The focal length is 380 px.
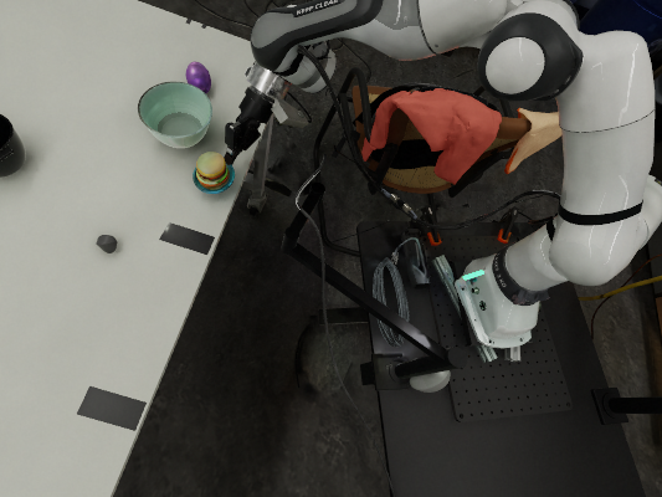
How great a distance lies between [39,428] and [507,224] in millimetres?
1152

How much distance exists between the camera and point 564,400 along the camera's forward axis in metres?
0.93

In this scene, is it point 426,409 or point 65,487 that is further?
point 426,409

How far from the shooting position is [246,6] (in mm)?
2247

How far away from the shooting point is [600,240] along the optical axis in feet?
1.89

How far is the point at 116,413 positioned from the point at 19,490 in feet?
0.57

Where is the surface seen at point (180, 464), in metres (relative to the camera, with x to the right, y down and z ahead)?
(-0.536, 0.767, 1.338)

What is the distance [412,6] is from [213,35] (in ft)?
2.42

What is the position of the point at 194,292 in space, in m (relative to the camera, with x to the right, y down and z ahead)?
(-0.291, 0.094, 0.802)

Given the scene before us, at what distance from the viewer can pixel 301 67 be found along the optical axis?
0.70 m

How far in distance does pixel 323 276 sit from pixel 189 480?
3.797 feet

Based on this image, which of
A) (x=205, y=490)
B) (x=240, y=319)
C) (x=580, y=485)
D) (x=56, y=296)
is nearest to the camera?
(x=56, y=296)

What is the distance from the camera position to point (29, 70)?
0.91m

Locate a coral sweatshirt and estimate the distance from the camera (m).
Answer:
[452,123], 0.944 m

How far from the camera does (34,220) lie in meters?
0.78

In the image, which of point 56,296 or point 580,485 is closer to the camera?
point 56,296

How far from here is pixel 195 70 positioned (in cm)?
93.9

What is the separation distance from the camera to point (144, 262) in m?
0.80

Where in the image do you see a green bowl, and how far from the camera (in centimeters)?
(179, 113), 94.9 centimeters
